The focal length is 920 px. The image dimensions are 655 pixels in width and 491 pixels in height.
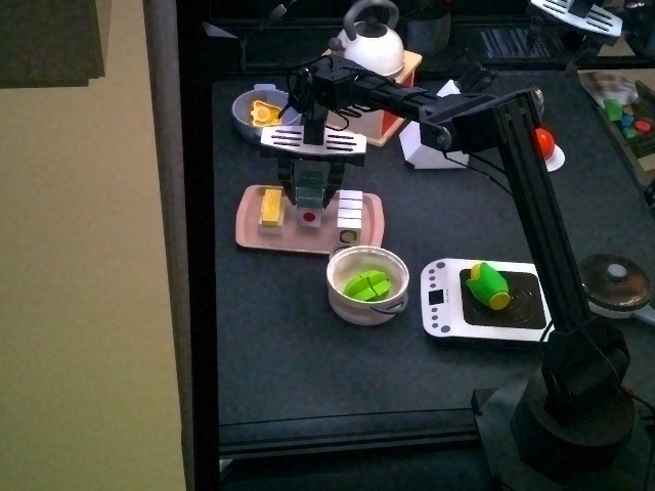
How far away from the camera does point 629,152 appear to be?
5.971 feet

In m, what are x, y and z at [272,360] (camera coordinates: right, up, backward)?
(-0.073, -0.153, -1.218)

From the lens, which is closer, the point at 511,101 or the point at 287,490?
the point at 511,101

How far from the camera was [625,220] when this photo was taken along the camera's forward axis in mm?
1473

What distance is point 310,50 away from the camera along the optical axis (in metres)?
1.817

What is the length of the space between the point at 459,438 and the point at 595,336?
0.222m

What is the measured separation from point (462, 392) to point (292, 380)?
8.71 inches

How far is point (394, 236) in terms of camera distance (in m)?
1.415

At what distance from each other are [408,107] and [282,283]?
0.373 m

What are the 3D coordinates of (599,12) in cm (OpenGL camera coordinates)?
(43.1, 36.9, -145.7)

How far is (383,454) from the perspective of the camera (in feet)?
3.650

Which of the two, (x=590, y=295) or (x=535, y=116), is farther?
(x=590, y=295)

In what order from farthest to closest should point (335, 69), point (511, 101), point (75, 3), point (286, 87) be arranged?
1. point (75, 3)
2. point (286, 87)
3. point (335, 69)
4. point (511, 101)

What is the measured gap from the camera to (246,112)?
1607 mm

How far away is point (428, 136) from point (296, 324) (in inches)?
15.04

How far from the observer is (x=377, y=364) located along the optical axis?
4.009ft

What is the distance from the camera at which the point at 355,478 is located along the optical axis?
1091 millimetres
